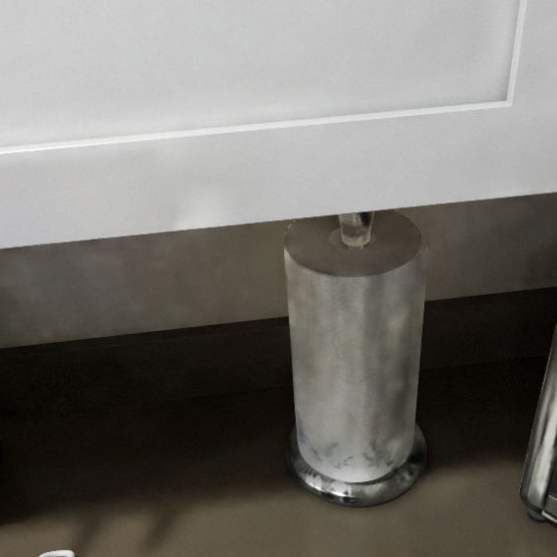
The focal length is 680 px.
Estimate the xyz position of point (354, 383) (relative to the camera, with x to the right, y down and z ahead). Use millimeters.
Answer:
(73, 101, 646)

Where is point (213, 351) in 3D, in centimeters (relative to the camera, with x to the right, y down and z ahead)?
(-8.1, 9.1, 85.2)

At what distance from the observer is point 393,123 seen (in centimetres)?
36.1

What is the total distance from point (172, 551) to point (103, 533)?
0.08 meters

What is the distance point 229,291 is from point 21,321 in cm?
25.2

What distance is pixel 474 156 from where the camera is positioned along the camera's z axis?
377 mm

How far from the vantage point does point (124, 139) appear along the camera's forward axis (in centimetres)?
35.5

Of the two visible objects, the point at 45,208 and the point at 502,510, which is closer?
the point at 45,208

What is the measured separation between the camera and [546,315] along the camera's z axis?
0.87 m

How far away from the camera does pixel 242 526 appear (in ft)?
2.39

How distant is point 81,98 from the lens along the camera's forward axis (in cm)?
34.5

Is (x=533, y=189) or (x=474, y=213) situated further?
(x=474, y=213)

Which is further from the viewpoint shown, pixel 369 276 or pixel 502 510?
pixel 502 510

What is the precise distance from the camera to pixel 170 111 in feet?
1.16

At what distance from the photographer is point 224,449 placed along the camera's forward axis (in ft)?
2.69

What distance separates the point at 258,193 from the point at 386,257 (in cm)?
24.3

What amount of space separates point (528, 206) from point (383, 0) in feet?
1.73
